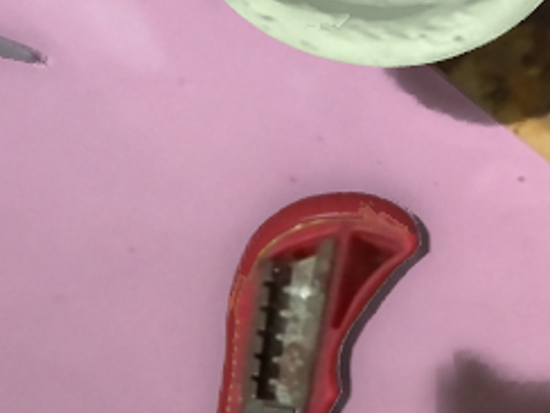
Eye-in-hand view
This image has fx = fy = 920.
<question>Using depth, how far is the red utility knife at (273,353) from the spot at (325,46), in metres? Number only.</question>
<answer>0.146</answer>
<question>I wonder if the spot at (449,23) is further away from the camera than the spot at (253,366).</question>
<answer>no</answer>
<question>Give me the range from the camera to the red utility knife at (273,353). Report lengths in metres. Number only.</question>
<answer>0.290</answer>
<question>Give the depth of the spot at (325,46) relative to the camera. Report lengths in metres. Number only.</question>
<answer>0.164</answer>
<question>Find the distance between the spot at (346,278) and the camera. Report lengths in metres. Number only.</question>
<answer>0.272</answer>
